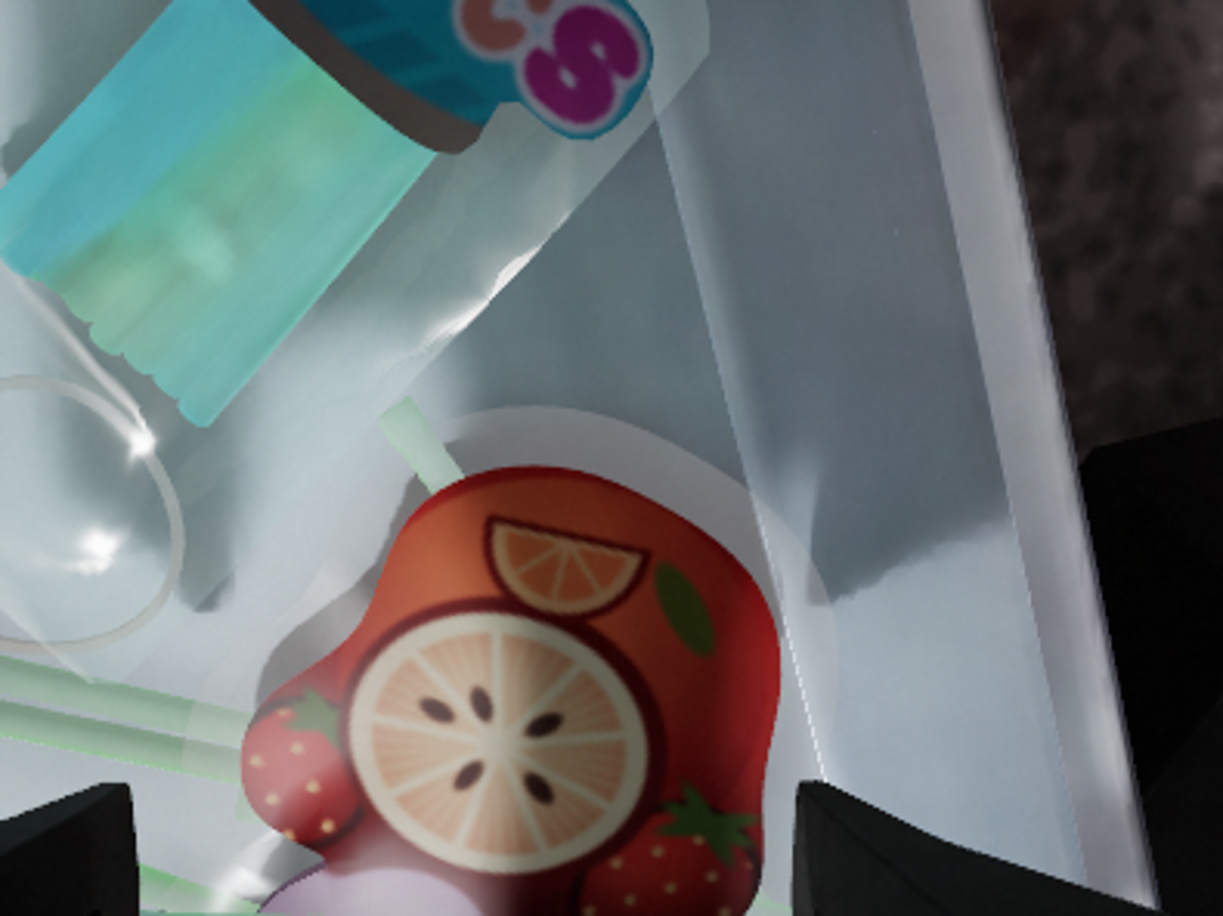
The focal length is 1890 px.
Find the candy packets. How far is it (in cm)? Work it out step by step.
Pixel: (561, 651)
Edge pixels: (226, 657), (838, 668)
Size in pixels = √((838 - 226)² + (668 - 657)²) = 612 px
True size ≈ 6.8 cm
Depth = focal length · true size / size in pixels = 1890 · 6.8 / 612 = 21.0 cm
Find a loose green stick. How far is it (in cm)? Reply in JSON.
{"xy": [147, 704], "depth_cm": 21.3}
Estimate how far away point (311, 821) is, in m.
0.215
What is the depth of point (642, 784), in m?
0.213
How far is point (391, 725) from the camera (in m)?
0.211
